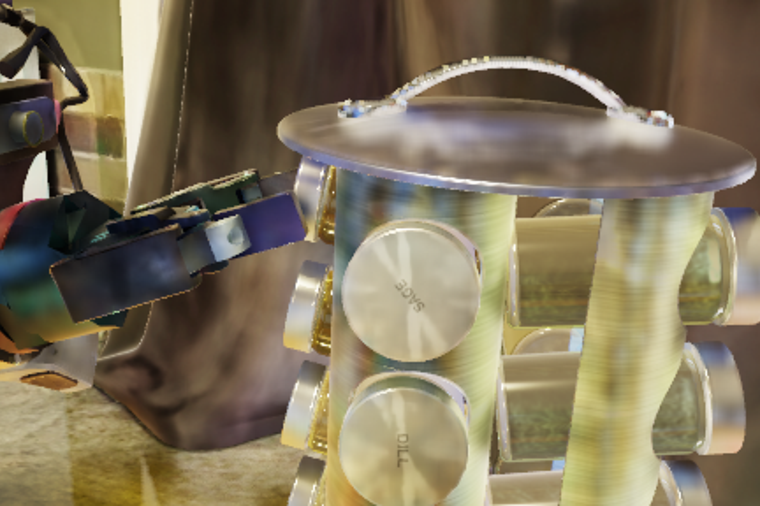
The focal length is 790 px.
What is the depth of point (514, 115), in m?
0.30
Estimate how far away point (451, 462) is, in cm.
26.5
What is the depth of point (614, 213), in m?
0.27
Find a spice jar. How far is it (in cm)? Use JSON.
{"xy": [701, 380], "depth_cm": 30.0}
